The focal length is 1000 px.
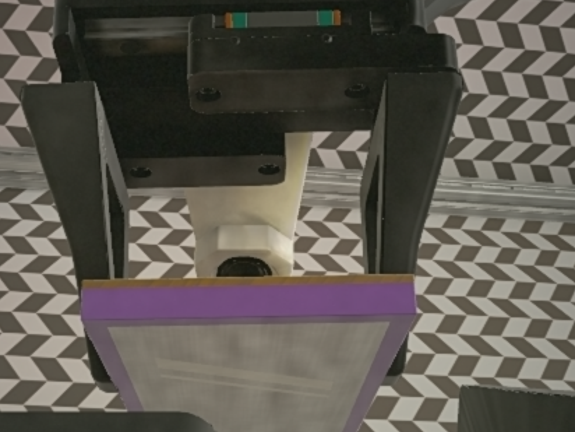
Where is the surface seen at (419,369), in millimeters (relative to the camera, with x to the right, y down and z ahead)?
(110, 128, 836)

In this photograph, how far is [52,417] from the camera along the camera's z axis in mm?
102

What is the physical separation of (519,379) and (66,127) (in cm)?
66.2

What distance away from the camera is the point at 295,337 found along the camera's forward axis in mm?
220

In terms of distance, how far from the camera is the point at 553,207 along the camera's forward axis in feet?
3.394

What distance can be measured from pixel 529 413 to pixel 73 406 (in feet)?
2.108

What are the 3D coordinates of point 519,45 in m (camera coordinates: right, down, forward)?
(0.215, -0.158, 0.943)

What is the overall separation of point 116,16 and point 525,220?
817 mm

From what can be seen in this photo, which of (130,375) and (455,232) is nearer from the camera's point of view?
(130,375)

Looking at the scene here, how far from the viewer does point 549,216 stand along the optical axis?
3.375 feet

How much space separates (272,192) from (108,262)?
0.107 meters

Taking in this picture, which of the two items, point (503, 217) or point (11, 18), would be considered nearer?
point (11, 18)

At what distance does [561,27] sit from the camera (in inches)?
36.83

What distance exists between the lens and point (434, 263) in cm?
95.4

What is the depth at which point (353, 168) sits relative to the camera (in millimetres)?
1010

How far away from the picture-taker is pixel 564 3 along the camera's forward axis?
0.921 m

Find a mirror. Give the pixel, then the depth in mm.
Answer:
[277, 397], 273 mm

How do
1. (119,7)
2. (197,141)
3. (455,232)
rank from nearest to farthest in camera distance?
1. (119,7)
2. (197,141)
3. (455,232)
